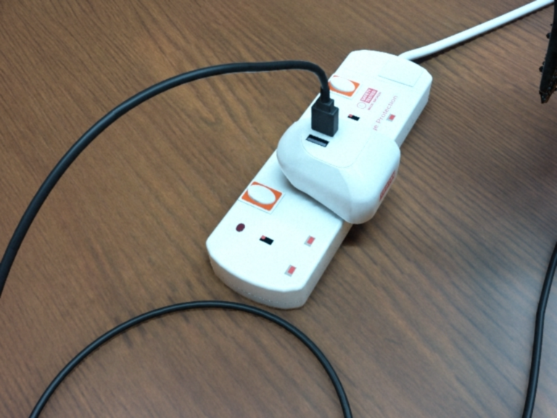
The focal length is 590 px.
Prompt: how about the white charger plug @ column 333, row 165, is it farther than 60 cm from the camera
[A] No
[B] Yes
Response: [A] No

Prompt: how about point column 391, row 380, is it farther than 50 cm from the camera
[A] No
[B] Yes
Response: [A] No

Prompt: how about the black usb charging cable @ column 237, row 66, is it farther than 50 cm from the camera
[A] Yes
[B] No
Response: [B] No

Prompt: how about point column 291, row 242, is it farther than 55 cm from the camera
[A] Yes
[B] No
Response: [B] No

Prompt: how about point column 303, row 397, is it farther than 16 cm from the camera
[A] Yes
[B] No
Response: [A] Yes

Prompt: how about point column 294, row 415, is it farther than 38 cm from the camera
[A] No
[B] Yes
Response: [A] No

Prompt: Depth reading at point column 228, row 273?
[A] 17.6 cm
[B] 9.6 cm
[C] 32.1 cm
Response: [C] 32.1 cm

